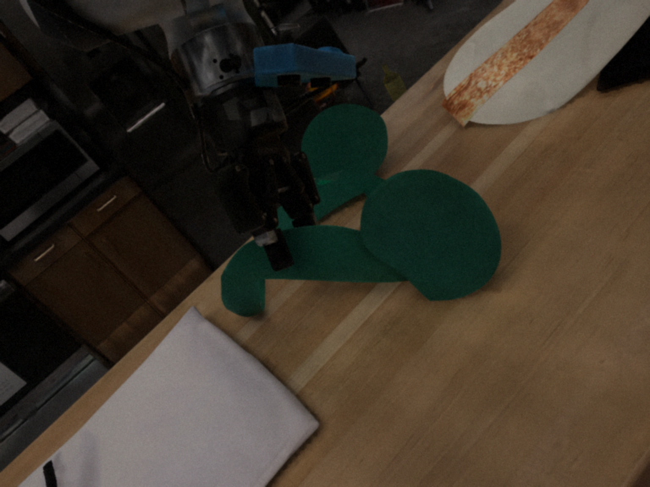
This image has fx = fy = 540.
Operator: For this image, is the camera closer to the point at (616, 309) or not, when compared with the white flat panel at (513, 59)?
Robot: yes
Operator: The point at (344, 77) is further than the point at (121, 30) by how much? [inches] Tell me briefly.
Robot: Around 4 inches deeper.
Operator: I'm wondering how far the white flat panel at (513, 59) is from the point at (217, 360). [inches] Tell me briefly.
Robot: Best guess: 19 inches.
